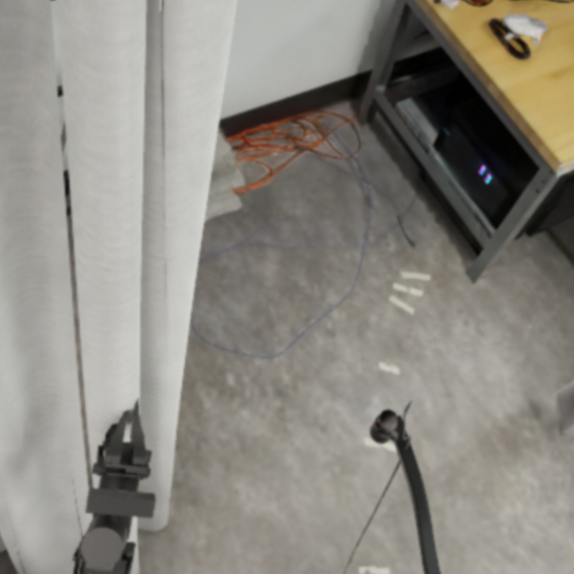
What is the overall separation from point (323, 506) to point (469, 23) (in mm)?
1615

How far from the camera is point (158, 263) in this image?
38.56 inches

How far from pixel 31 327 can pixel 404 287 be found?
6.638 ft

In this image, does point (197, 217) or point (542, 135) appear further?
point (542, 135)

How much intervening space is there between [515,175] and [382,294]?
2.091 ft

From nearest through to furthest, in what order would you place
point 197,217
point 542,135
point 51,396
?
point 197,217 → point 51,396 → point 542,135

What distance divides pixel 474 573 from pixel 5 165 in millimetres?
2187

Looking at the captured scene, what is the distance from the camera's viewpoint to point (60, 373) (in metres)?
1.213

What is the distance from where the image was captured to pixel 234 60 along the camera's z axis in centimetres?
272.2

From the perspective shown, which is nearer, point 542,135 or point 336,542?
point 542,135

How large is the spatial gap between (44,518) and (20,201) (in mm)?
1035

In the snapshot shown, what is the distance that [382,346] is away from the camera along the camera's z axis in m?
2.840

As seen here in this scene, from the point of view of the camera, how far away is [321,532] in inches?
99.40

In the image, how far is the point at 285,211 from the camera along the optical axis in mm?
3030

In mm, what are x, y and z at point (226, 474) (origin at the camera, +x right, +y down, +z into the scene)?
(-189, 587, 2559)

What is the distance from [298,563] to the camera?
247.5cm

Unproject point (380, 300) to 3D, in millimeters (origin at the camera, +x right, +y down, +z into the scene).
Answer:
(344, 47, 2922)

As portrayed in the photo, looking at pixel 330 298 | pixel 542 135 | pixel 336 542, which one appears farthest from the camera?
pixel 330 298

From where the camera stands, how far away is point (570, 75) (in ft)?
8.187

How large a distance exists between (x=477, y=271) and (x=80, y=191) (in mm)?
2353

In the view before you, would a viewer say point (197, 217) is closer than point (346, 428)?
Yes

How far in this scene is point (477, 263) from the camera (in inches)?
115.49

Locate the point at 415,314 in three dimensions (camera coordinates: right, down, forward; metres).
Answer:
(0.470, 0.100, 2.918)
